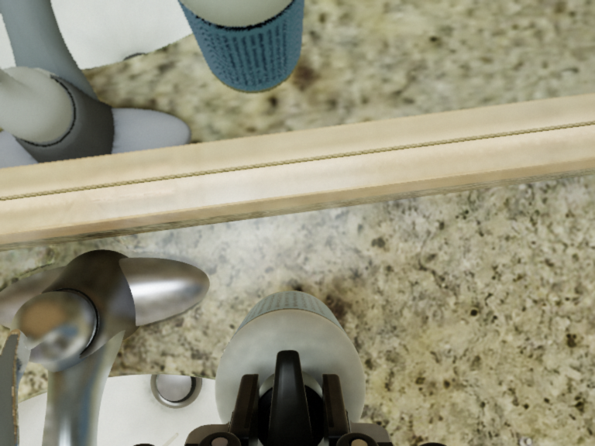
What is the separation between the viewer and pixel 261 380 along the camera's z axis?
18.1 centimetres

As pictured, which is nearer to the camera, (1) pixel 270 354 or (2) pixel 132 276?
(1) pixel 270 354

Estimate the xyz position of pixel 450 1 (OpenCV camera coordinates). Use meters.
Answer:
(0.026, -0.038, 0.078)

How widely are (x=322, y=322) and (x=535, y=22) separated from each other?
0.465ft

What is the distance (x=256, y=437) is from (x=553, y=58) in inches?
5.71

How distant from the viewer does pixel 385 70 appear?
10.7 cm

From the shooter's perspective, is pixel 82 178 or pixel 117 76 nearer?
pixel 117 76

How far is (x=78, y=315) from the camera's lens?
26.7cm

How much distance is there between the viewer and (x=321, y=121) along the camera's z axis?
147 millimetres

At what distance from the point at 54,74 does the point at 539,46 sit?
0.10m

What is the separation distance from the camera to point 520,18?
88mm

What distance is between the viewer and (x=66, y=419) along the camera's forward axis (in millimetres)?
272

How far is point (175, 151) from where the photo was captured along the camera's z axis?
0.527 ft

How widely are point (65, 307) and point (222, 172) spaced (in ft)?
0.44

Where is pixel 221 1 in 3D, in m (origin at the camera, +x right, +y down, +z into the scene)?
(-0.011, -0.034, 0.069)

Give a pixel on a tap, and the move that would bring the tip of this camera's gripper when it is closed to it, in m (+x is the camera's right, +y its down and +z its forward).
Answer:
(155, 293), offset (-0.101, -0.015, 0.158)

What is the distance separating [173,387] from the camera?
49.0 centimetres

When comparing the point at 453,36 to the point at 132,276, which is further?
the point at 132,276
